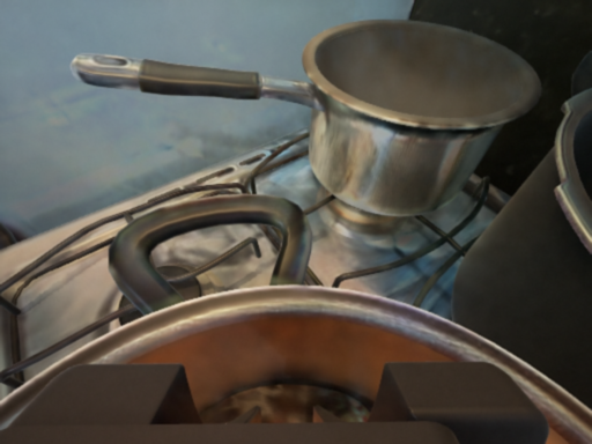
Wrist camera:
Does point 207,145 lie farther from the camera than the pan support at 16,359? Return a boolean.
True
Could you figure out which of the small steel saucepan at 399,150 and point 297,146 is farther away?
Point 297,146.
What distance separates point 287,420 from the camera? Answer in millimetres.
About 172 millimetres.
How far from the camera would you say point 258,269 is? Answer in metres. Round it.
About 0.29 metres.
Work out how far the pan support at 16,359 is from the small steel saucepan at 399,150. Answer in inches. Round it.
About 13 inches.
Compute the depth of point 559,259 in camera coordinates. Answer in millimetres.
About 120 millimetres.
